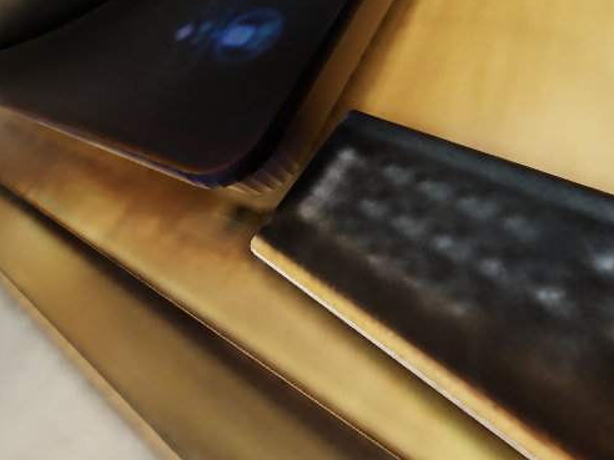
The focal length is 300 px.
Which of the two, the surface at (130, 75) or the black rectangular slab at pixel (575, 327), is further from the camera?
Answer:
For the surface at (130, 75) versus the black rectangular slab at pixel (575, 327), the deeper object is the surface at (130, 75).
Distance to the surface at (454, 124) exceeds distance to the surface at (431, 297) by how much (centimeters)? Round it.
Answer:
The additional distance from the camera to the surface at (454, 124), beyond the surface at (431, 297), is 3 cm.
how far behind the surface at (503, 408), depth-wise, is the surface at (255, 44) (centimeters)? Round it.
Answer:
The depth of the surface at (255, 44) exceeds that of the surface at (503, 408) by 3 cm.
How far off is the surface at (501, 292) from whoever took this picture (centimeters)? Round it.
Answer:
Seen from the camera, the surface at (501, 292) lies at a depth of 7 cm.
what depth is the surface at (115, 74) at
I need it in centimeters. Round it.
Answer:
The camera depth at the surface at (115, 74) is 11 cm.
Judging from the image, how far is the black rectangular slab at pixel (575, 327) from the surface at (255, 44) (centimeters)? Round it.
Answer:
The estimated distance from the surface at (255, 44) to the black rectangular slab at pixel (575, 327) is 11 cm.
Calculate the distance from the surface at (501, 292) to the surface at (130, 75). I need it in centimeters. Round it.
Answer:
Measured in 3D, the distance from the surface at (501, 292) to the surface at (130, 75) is 13 cm.
